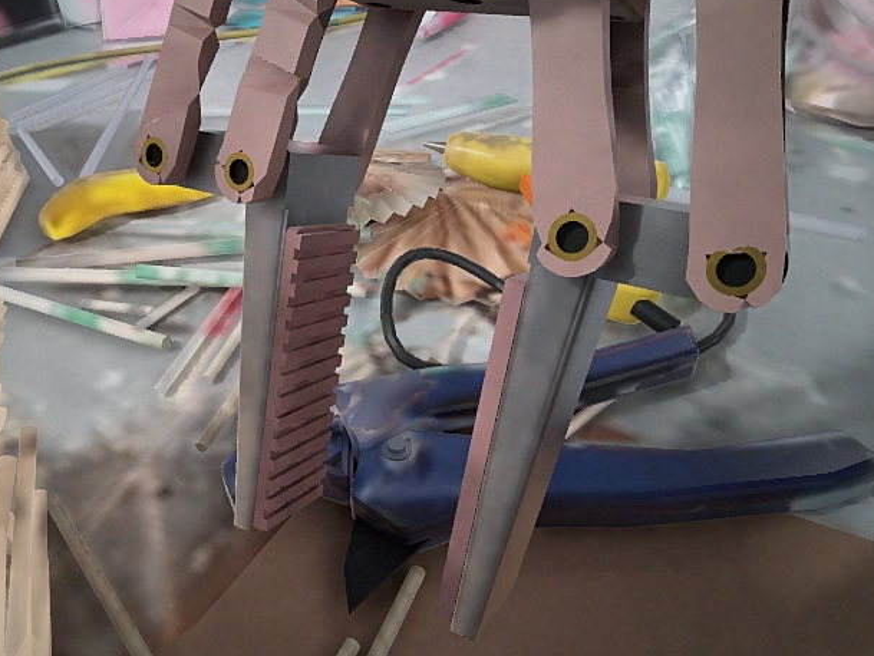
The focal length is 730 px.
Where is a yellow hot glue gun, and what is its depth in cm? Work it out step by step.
Position in the image: (488, 167)
Edges: (475, 180), (496, 135)
Apparent size = sqrt((496 - 475)^2 + (180 - 135)^2) = 50 px
Physical size: about 2.4 cm
Distance from the camera = focal length * physical size / apparent size = 730 * 2.4 / 50 = 35.0 cm
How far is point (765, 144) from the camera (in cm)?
7.8
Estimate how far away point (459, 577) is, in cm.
11.5
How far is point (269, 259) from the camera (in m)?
0.12
